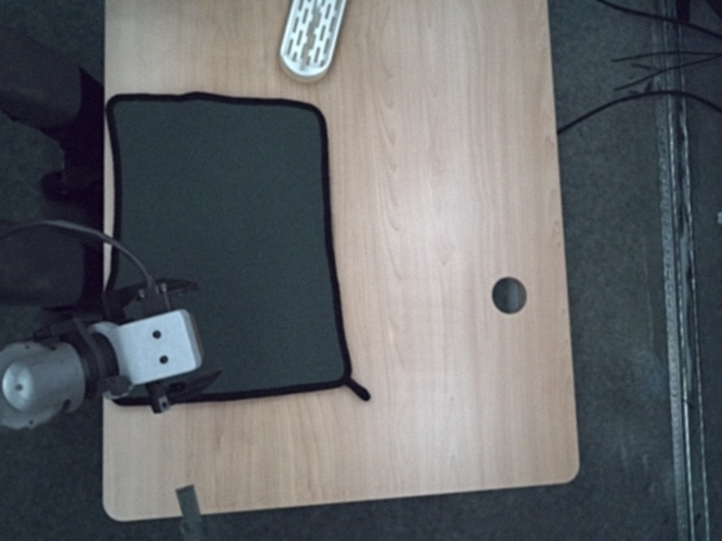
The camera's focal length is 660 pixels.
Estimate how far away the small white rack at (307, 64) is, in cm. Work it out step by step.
Real size ≈ 6.6 cm
Opposite edges: (284, 31), (334, 44)
Size in the image = √((334 − 284)² + (44 − 31)²) = 52 px
Distance = focal length × real size ÷ size in the image = 660 × 6.6 ÷ 52 = 83.8 cm
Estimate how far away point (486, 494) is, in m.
1.51
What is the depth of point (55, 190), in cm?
133.1
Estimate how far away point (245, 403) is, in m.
0.80
